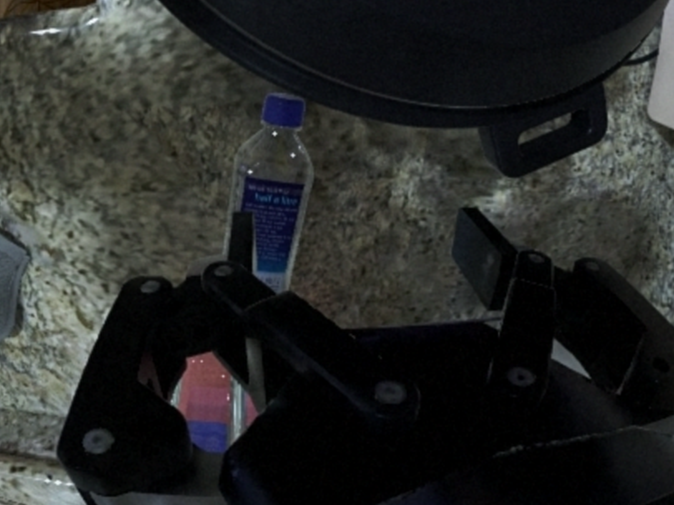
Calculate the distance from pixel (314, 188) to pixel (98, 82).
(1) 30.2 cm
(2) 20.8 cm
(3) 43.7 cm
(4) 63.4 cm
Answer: 2
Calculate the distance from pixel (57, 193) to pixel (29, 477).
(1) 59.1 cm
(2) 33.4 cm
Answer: 2
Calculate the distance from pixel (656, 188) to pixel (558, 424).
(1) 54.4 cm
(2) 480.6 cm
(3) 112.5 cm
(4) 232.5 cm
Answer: 1
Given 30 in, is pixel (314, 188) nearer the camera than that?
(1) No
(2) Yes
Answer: 2
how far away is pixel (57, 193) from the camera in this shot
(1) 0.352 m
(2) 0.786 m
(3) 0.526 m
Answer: 1
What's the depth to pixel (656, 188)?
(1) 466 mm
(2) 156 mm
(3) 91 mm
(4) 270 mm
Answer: 1
